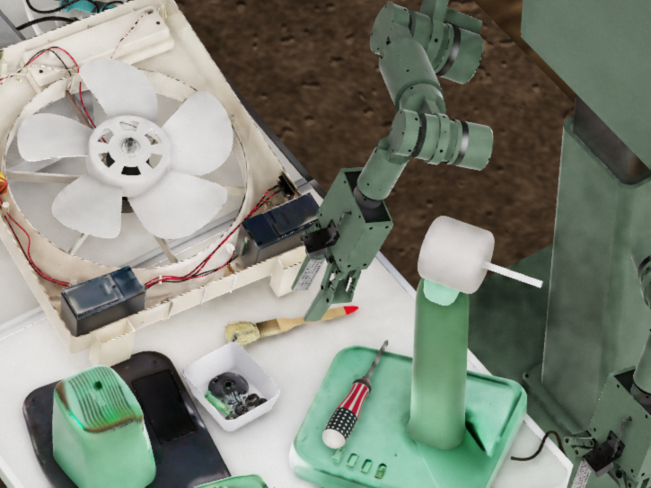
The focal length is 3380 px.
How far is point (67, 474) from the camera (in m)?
4.232
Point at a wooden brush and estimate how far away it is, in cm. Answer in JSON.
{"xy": [265, 328], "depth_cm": 438.9}
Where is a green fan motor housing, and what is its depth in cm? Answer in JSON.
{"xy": [89, 418], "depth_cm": 412.2}
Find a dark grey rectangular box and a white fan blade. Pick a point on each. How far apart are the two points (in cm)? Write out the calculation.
Dark grey rectangular box: at (101, 295), depth ≈ 429.1 cm
White fan blade: at (168, 207), depth ≈ 439.0 cm
Gap in the image plane ≈ 13.8 cm
Depth gap = 439.0 - 429.1 = 9.9 cm
Total distance = sqrt(gap in the image plane^2 + depth gap^2) = sqrt(13.8^2 + 9.9^2) = 17.0 cm
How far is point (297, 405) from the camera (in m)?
4.319
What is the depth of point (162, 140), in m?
4.431
